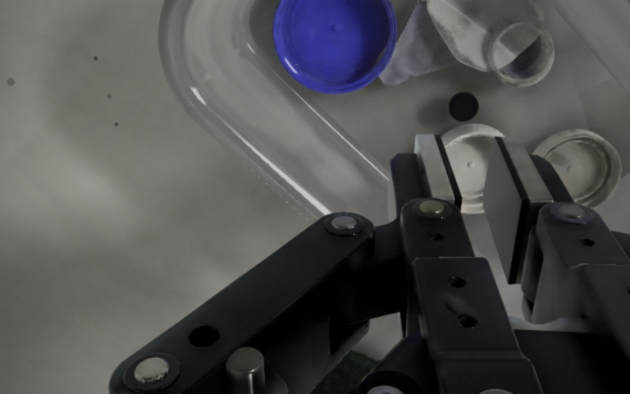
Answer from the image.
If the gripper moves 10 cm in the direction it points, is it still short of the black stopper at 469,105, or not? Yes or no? No
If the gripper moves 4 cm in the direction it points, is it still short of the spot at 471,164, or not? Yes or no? Yes
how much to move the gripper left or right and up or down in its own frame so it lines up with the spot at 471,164 1.5 cm to the right, 2.5 cm down
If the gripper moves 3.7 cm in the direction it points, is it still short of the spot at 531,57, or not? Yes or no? Yes
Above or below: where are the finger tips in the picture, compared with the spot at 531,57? Below
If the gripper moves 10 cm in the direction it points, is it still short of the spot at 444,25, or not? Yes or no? No
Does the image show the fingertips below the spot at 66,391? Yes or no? No
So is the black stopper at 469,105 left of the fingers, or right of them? right
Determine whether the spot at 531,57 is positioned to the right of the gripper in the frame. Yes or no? Yes
